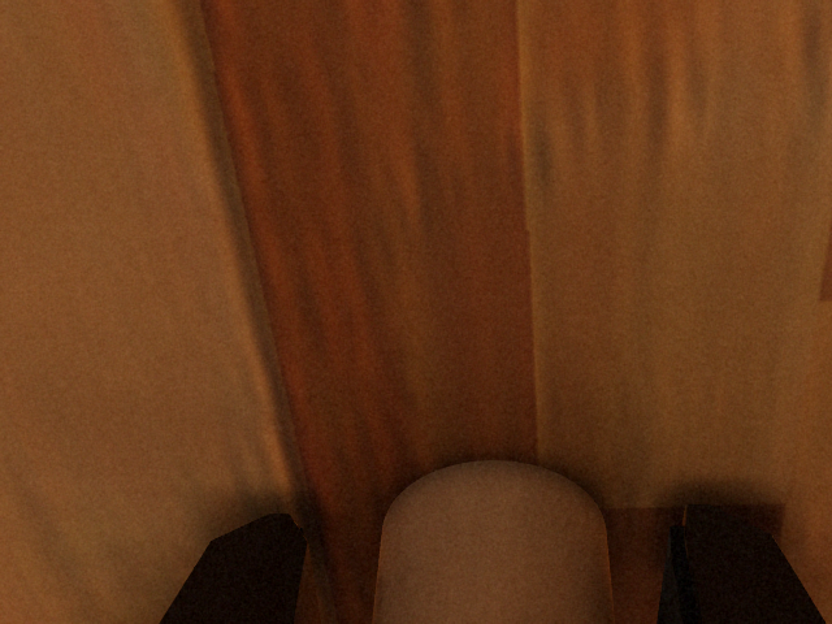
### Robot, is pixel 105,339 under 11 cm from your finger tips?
yes

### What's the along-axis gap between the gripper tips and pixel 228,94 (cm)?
I'd say 0.6 cm.

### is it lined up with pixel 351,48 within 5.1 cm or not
no

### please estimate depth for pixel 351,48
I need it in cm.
Pixel 351,48 sits about 10.1 cm away.

